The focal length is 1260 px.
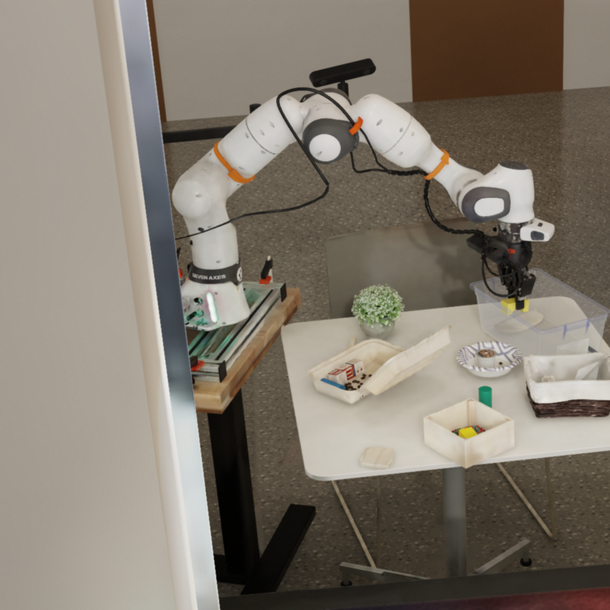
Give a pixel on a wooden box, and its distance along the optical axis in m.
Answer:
(462,416), 2.669 m

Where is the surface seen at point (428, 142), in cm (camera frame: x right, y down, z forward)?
(27.4, -36.3, 281.8)

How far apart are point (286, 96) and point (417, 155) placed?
0.320m

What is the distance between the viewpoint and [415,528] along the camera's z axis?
364.3 centimetres

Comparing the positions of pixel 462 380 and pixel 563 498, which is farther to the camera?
pixel 563 498

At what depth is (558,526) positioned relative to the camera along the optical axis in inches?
141.66

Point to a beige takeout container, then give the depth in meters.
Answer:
[376, 352], 3.000 meters

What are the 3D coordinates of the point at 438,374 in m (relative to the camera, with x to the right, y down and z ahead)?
(0.309, 0.160, 2.920)

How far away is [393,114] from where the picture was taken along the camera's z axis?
2773 millimetres

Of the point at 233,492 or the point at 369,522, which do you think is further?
the point at 369,522

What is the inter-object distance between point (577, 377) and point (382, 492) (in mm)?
1285

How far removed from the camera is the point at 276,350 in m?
4.789

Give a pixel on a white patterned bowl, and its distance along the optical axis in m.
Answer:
[510,361], 2.934 m

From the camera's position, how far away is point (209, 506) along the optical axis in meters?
3.826

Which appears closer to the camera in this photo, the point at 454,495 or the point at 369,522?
the point at 454,495

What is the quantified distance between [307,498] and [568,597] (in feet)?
6.150

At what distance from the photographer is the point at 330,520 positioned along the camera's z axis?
12.170 feet

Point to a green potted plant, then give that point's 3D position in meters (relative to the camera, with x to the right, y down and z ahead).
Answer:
[380, 325], at (0.184, 0.050, 3.067)

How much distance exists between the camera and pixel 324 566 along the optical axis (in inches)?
137.83

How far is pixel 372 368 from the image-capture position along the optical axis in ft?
9.698

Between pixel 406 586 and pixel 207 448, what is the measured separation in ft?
5.349
